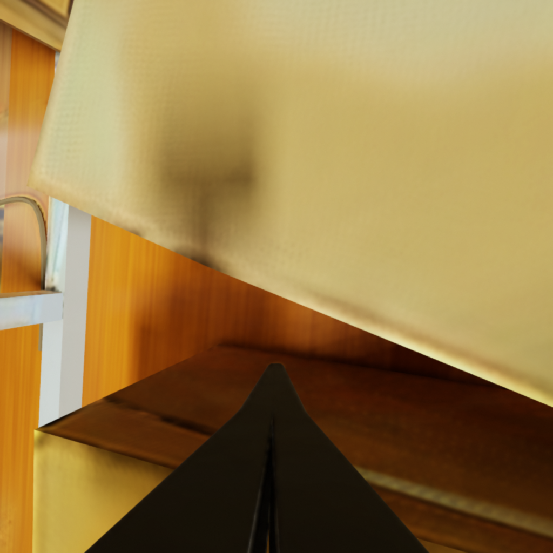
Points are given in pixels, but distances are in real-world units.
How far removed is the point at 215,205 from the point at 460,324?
0.091 m

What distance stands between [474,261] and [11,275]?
0.449 metres

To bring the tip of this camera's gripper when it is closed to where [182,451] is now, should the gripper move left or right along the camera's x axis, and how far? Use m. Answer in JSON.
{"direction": "left", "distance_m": 0.036}

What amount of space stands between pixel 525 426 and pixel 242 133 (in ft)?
0.645

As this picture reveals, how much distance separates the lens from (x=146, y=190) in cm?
14.0

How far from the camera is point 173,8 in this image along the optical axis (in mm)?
135

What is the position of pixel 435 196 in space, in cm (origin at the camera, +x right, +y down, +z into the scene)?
(4.8, -2.4, 10.7)

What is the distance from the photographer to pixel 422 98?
10.9cm

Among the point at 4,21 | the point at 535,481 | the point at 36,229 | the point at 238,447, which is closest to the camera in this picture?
the point at 238,447

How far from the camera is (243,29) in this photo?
0.128 metres

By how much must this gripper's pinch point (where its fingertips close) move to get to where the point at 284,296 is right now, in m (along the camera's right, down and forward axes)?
(0.003, -0.026, 0.008)

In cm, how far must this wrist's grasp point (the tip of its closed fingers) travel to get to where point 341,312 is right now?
3.0

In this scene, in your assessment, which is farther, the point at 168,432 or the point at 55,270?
the point at 55,270

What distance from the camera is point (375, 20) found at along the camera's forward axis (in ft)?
0.374

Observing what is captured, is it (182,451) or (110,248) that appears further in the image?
(110,248)

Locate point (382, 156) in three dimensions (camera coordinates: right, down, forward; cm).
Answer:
(3.4, -3.8, 11.2)

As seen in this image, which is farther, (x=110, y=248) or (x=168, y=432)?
(x=110, y=248)

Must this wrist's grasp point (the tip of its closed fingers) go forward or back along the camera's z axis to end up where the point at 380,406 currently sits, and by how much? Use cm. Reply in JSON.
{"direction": "forward", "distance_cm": 7.8}

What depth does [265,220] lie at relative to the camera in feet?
0.405

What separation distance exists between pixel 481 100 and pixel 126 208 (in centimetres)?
13.0

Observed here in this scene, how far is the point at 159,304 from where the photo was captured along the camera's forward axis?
324mm

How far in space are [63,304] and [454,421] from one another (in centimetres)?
32.8

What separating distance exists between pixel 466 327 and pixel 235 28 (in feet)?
0.428

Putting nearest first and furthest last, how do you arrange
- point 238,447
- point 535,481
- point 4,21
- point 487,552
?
point 238,447, point 487,552, point 535,481, point 4,21

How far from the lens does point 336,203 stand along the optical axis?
116mm

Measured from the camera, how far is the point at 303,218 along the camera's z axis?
11.9 centimetres

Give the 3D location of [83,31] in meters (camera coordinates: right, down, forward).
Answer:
(-0.081, -0.103, 0.148)
